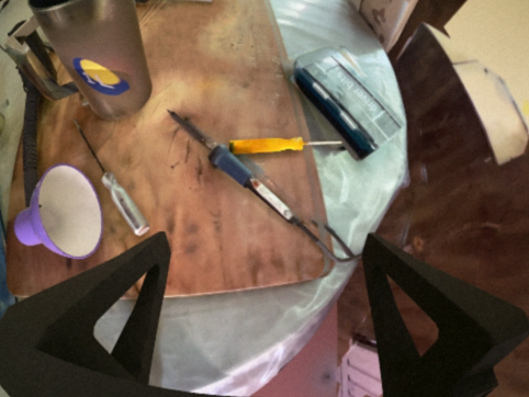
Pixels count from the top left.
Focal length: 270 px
For alignment with the soldering iron cord at pixel (313, 236), what lateral step should the arm take? (Unit: cm) No need to be exact. Number only. Positive means right.
+6
What distance separates the pale teal case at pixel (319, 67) from the camera? (Unit: cm) No need to be exact. Number only.
39
How far must I push the gripper forward so the fingertips line up with the purple desk lamp at pixel (74, 210)? (Unit: cm) No need to be exact. Number only.
14
L/R offset to the pale teal case from the tips? (Unit: cm) No need to be exact. Number only. Count right as positive.
+9
